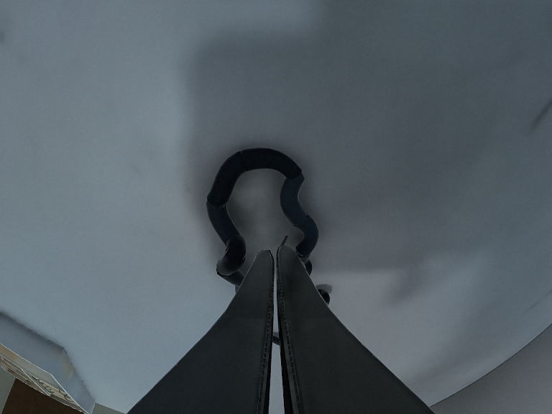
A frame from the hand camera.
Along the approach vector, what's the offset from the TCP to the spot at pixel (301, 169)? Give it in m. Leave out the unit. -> 0.007
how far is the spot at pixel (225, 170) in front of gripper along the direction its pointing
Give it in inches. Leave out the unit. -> 0.2
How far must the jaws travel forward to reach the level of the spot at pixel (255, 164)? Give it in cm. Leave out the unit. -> 0.5
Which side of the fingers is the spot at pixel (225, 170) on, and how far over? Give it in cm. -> left by 1.3
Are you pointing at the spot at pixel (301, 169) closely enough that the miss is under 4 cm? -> Yes
